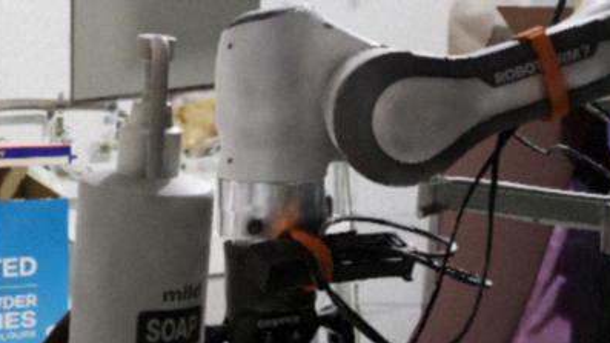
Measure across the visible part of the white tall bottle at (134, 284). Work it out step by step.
Physical span ≈ 7.8 cm
Edges: (72, 281), (207, 289)
Apparent span = √((207 − 72)² + (289 − 281)²) = 135 px
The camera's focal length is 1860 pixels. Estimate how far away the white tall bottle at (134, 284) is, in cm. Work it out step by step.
Depth = focal length × physical span ÷ apparent span = 1860 × 7.8 ÷ 135 = 107.5 cm
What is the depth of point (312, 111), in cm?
143.7
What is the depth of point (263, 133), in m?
1.427
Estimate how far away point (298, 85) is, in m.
1.425
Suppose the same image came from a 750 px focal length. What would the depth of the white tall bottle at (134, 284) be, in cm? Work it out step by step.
Depth = focal length × physical span ÷ apparent span = 750 × 7.8 ÷ 135 = 43.3 cm
